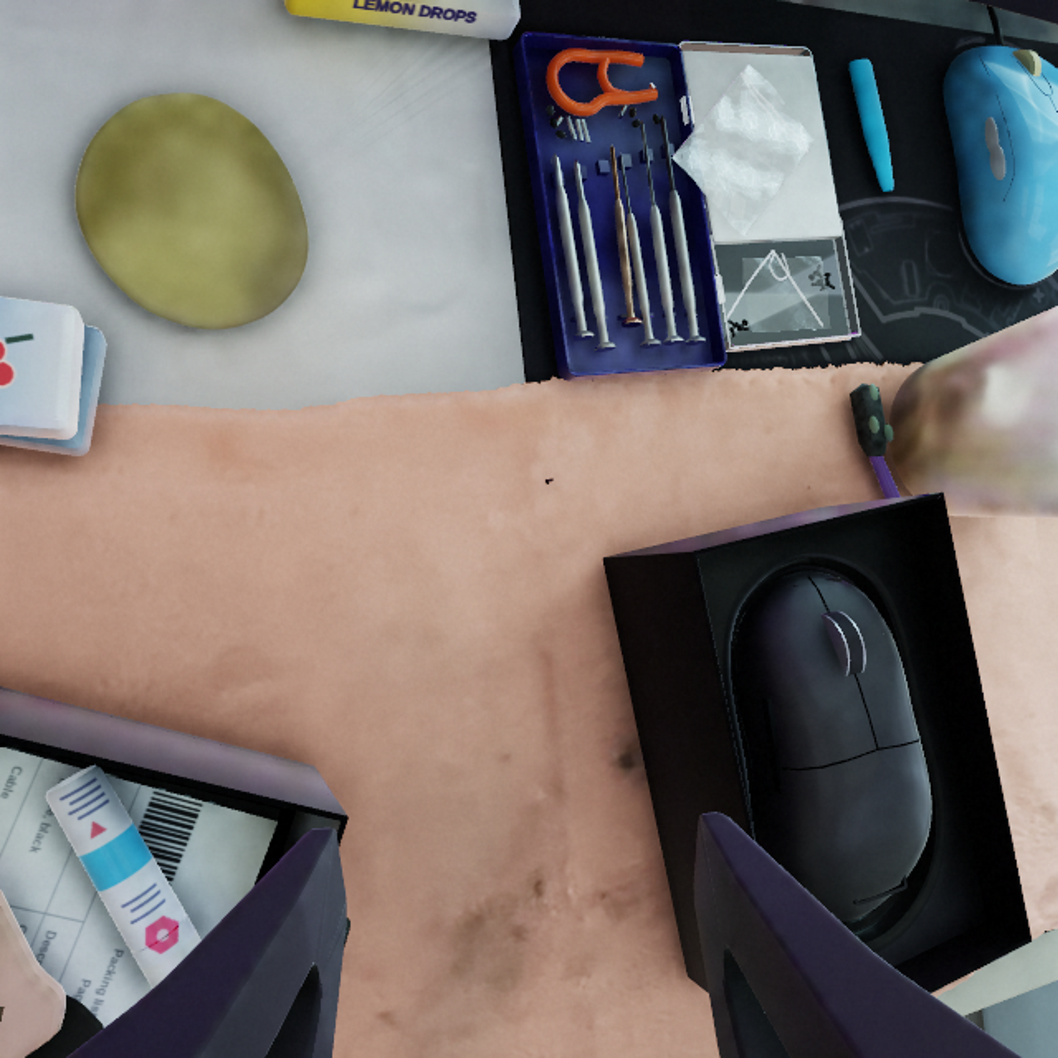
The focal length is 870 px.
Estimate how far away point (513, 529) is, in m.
0.330
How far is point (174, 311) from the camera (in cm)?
28.8
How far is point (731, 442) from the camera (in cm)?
36.7
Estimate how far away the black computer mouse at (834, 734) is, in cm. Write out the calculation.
True size ≈ 12.2 cm
Opposite edges: (814, 571), (857, 918)
Size in pixels = √((857 − 814)² + (918 − 571)²) = 350 px
Depth = focal length × true size / size in pixels = 870 × 12.2 / 350 = 30.3 cm
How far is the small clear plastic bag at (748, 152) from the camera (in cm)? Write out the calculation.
True size ≈ 4.5 cm
Opposite edges: (705, 117), (785, 181)
Size in pixels = √((785 − 705)² + (181 − 117)²) = 102 px
Depth = focal length × true size / size in pixels = 870 × 4.5 / 102 = 38.4 cm
